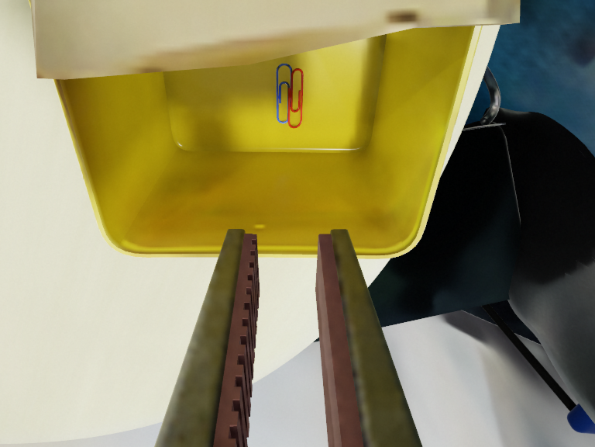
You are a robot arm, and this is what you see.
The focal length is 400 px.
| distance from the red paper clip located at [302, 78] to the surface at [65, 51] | 13 cm |
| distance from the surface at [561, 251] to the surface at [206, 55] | 62 cm |
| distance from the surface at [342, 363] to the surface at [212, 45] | 8 cm |
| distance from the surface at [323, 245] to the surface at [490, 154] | 57 cm |
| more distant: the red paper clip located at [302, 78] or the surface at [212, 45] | the red paper clip located at [302, 78] |
